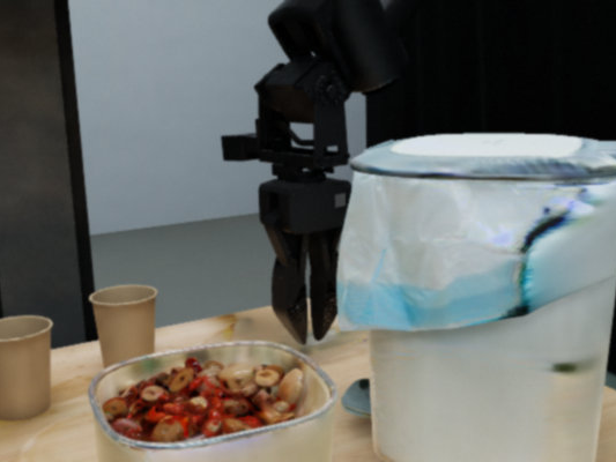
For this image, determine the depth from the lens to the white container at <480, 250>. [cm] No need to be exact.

About 54 cm

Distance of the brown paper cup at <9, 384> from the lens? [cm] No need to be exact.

About 76 cm

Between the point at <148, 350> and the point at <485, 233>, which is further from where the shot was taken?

The point at <148, 350>

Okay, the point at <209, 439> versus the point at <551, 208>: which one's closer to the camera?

The point at <209, 439>

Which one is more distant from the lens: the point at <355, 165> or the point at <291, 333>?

The point at <291, 333>

